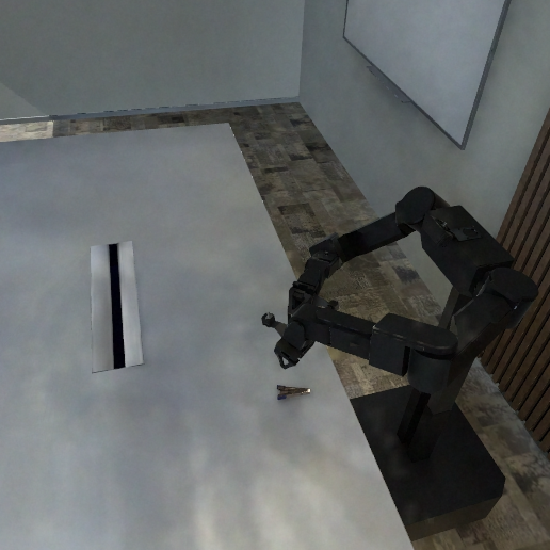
Estimate the camera's range to point 449,222. [m] Answer in JSON.
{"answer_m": 1.43}

depth from camera for point 390,447
[m] Answer in JSON.
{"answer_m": 2.14}

Please report the distance between the lens and point 78,138. [m] Answer in JSON.
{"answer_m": 2.48}

Range to point 339,473, in m? Answer in JSON.
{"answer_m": 1.21}

Say the depth of point 507,320. [m] Answer in JSON.
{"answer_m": 1.20}

